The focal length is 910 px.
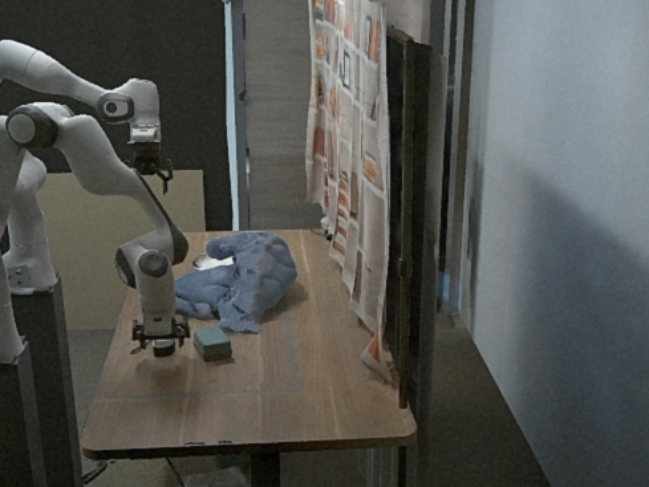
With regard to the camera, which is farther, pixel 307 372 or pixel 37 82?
pixel 37 82

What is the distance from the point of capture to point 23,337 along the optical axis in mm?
2442

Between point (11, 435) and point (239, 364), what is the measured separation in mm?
648

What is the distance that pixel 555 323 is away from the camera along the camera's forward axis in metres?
3.224

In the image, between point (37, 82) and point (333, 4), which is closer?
point (37, 82)

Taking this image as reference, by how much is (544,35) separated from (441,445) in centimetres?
159.8

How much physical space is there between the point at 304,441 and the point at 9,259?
1278 mm

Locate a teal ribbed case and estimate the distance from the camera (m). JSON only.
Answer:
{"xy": [207, 339], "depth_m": 2.335}

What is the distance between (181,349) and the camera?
2.392 meters

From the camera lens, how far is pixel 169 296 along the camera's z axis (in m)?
2.160

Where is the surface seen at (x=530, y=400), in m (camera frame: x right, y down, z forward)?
(0.803, 0.612, 3.547)

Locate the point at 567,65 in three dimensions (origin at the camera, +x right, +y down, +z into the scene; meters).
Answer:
(0.806, -0.590, 3.055)

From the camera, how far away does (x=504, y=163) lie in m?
3.851

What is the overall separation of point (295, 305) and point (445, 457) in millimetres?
1172

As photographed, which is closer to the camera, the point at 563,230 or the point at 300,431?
the point at 300,431

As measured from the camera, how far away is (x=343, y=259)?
287.7 centimetres

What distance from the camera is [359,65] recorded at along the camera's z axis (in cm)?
247.9

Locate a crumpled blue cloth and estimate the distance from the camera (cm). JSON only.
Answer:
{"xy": [251, 272], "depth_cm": 260.1}

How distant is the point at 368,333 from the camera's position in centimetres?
248.7
